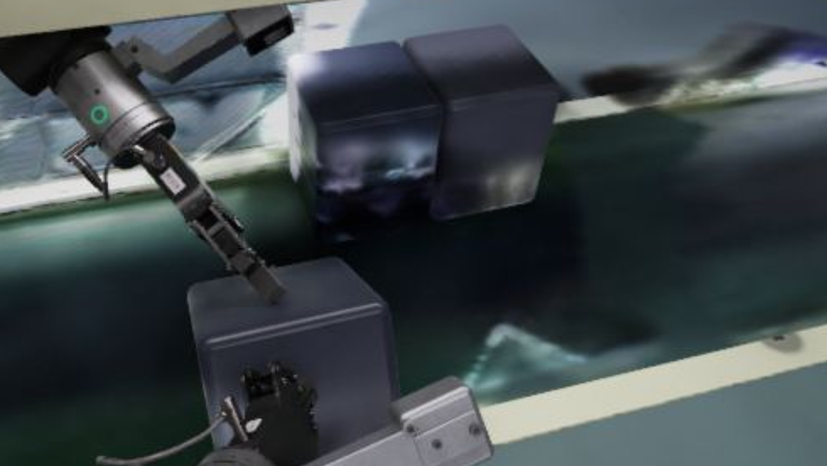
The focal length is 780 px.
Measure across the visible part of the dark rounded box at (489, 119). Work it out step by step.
Actual size ~ 23.6 cm
Endpoints: (474, 27), (505, 207)
Size in the image = sqrt((505 - 474)**2 + (207 - 27)**2) = 183 px
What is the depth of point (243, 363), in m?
0.57
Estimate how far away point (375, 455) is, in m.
0.39
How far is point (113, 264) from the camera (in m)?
0.94
